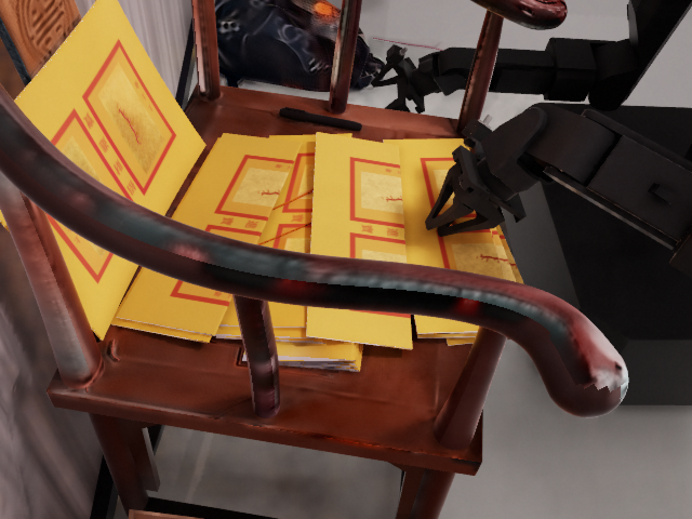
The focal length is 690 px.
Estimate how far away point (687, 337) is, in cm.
107.6
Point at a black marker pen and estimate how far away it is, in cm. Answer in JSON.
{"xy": [330, 122], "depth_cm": 101.1}
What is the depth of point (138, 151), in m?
0.84
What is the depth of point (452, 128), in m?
1.04
